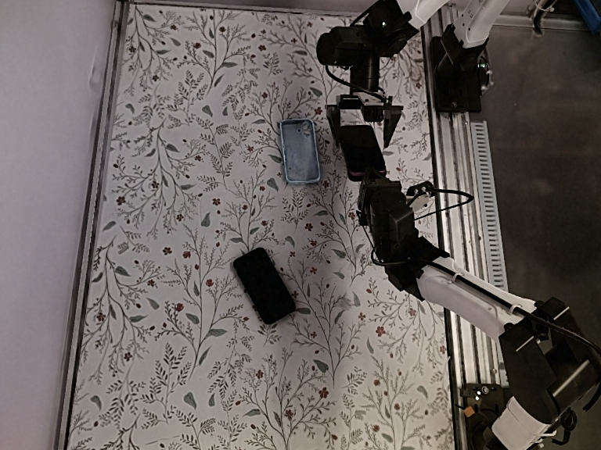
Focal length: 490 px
The distance from the camera to the light blue phone case at (304, 173) is 1.064 meters.
The distance from the camera to the surface at (304, 412) comes out to 0.918 meters.
Seen from the camera, the surface at (300, 276) lies at a depth of 0.996 meters.
The direct distance between the light blue phone case at (304, 173) and the surface at (72, 273) works out to 0.511 meters.
